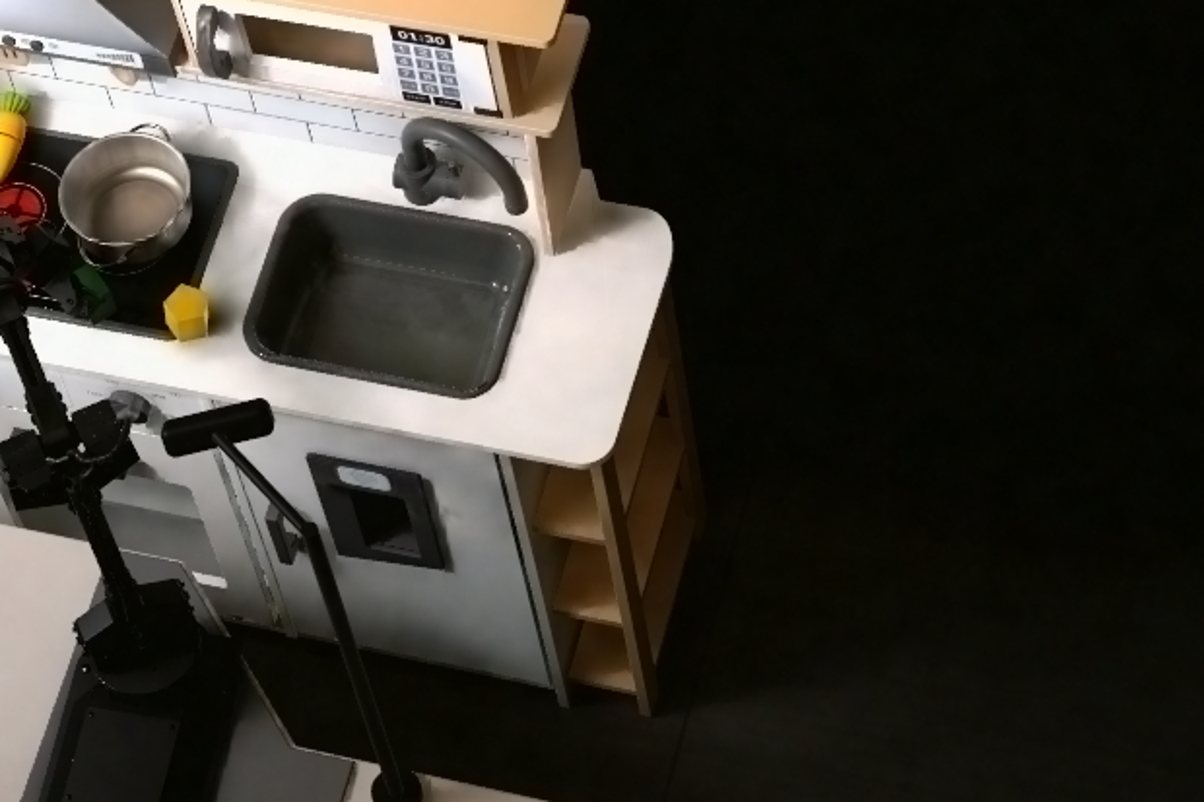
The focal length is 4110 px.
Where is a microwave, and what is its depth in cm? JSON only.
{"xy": [439, 78], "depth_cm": 342.7}
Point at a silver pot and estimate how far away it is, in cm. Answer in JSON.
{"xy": [150, 185], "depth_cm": 379.6}
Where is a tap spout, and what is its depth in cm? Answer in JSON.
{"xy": [428, 129], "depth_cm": 361.7}
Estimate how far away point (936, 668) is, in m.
4.01
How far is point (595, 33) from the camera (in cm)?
447.0
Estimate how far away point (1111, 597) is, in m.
4.02
